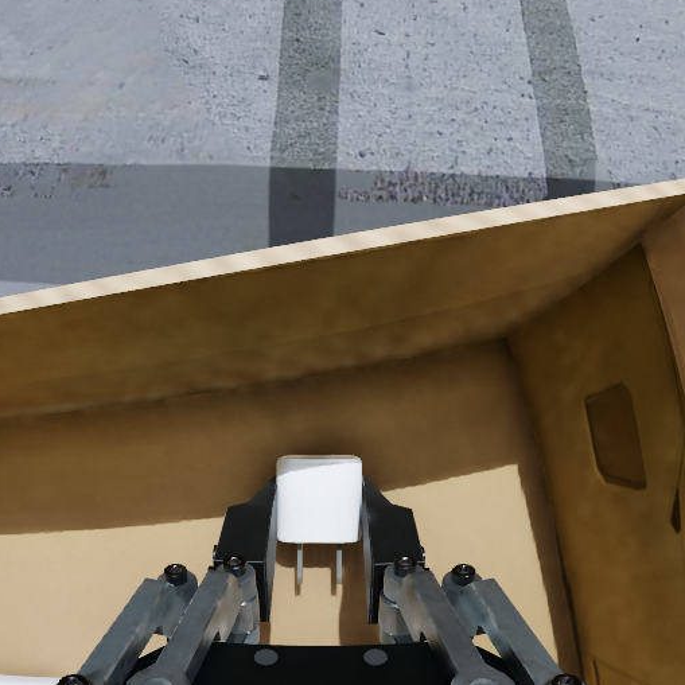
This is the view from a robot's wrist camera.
Do you think the small white charger plug located at column 311, row 514 or the spot at column 359, row 82 is closer to the camera?
The closer one is the small white charger plug located at column 311, row 514.
Do you think the spot at column 51, row 509 or the spot at column 635, row 84 is closer to the camera?
The closer one is the spot at column 51, row 509.
Do you think the spot at column 265, row 543 or the spot at column 490, row 575 is closer to the camera?
The closer one is the spot at column 265, row 543.
Do you think the spot at column 164, row 499 or the spot at column 206, row 599 is closer to the camera?
The closer one is the spot at column 206, row 599.
How far would I have to move to get from the small white charger plug located at column 311, row 514 to the spot at column 164, row 499 in a straight line?
They're about 63 millimetres apart.
Tell me how far it is between the spot at column 359, row 82 and the spot at column 265, row 543.
My estimate is 198 millimetres.
